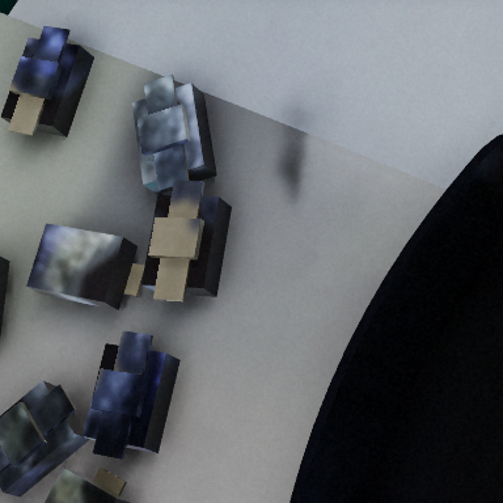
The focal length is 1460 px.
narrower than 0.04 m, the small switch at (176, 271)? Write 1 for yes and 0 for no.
1

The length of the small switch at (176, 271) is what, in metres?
That's around 0.034 m.

